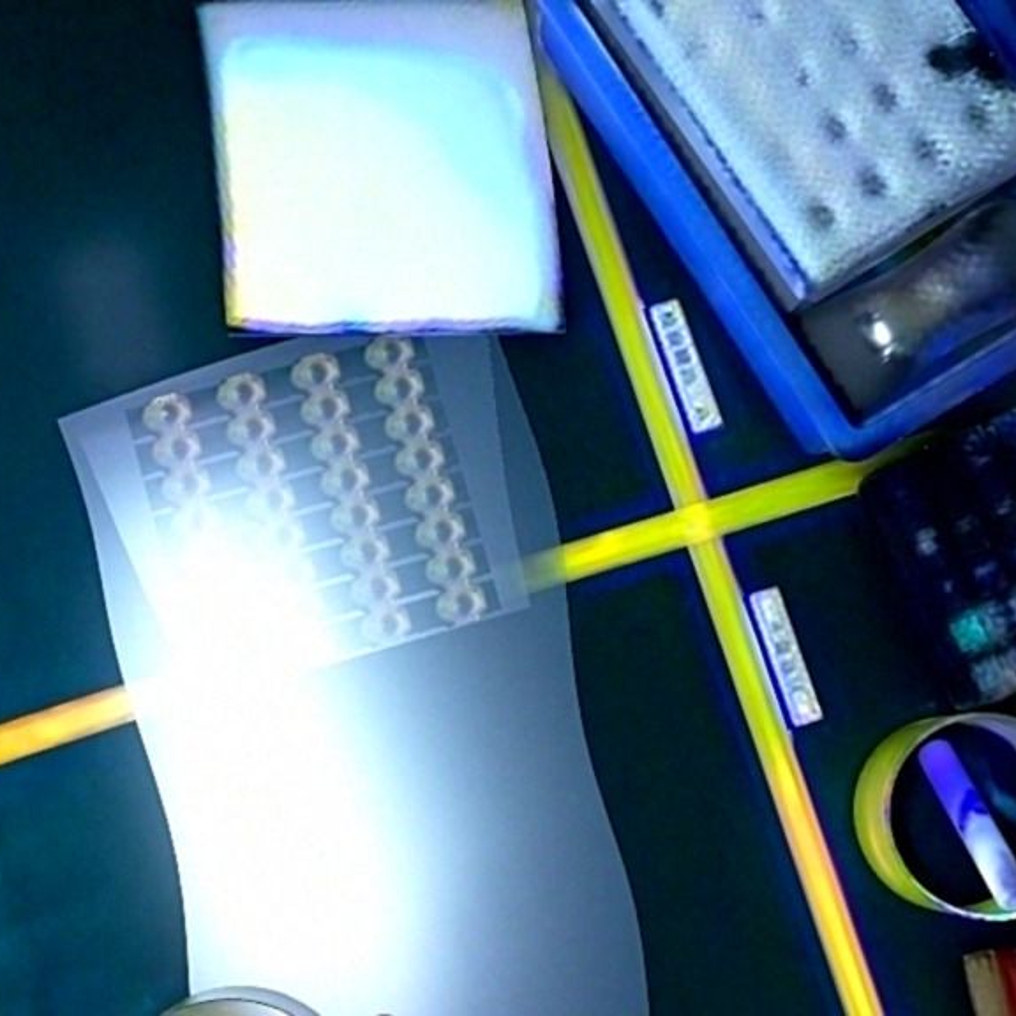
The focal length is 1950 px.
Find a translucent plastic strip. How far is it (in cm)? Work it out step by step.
Position in the image: (380, 872)
Edges: (146, 752), (571, 653)
Size in pixels = sqrt((571 - 146)^2 + (752 - 653)^2) = 436 px
Actual size ≈ 19.1 cm
Distance from the camera = focal length * actual size / size in pixels = 1950 * 19.1 / 436 = 85.4 cm
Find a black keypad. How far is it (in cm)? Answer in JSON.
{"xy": [972, 551], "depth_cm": 84.8}
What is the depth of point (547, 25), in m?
0.87
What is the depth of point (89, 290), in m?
0.89
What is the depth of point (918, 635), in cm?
85.9
